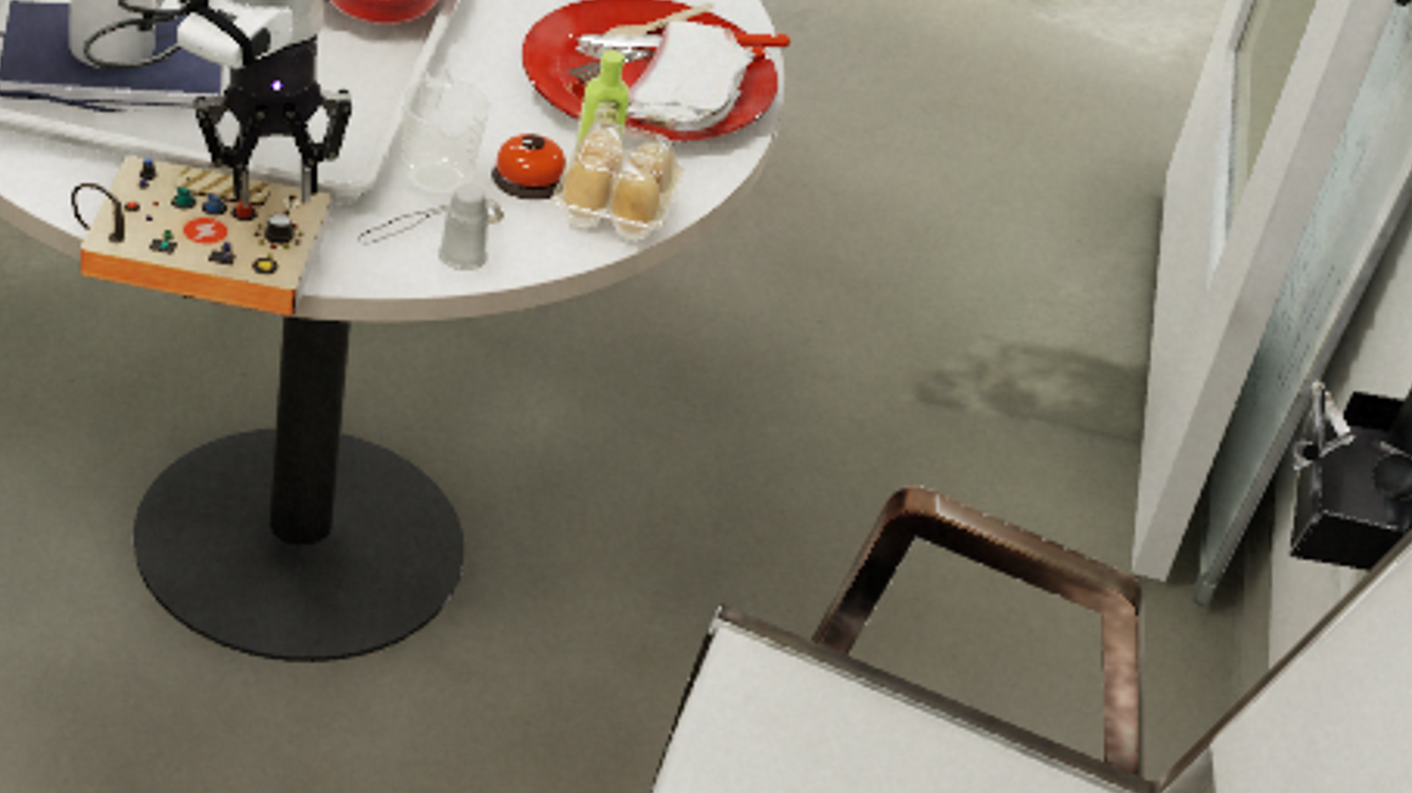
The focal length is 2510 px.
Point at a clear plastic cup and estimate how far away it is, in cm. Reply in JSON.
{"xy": [440, 144], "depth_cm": 229.5}
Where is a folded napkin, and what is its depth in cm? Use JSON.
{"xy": [695, 97], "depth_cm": 242.9}
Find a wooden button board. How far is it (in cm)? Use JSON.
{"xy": [216, 234], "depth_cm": 222.3}
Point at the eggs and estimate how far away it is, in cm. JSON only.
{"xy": [626, 191], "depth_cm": 227.5}
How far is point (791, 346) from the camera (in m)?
3.41
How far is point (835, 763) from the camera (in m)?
2.29
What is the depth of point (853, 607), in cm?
232.4
